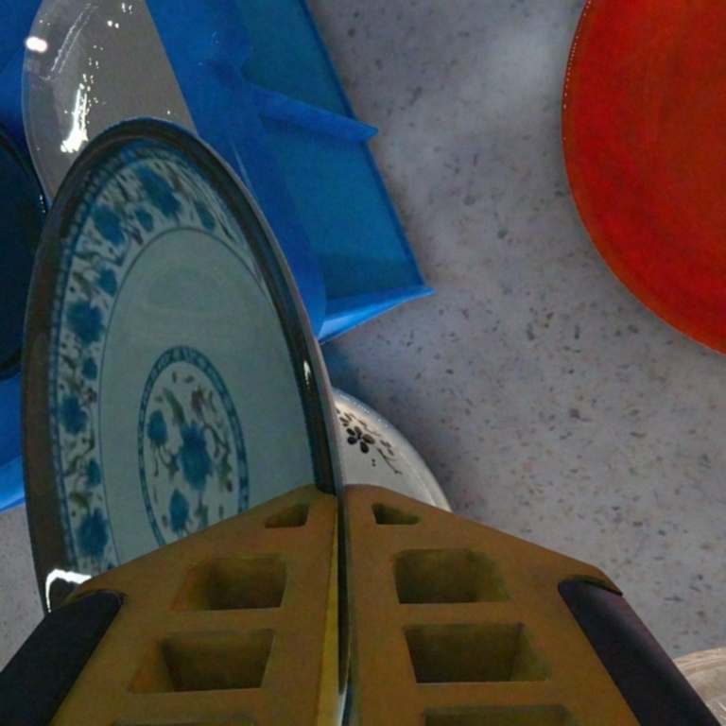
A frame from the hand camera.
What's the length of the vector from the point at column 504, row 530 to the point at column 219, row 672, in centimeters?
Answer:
about 20.6 centimeters
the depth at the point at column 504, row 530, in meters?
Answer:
about 0.253 meters
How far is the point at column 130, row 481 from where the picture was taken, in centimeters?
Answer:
about 17.6 centimeters
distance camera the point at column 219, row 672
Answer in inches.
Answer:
about 2.4 inches
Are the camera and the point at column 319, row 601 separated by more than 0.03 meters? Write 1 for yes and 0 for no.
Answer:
1
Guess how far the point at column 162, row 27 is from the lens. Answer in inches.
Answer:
about 6.9 inches
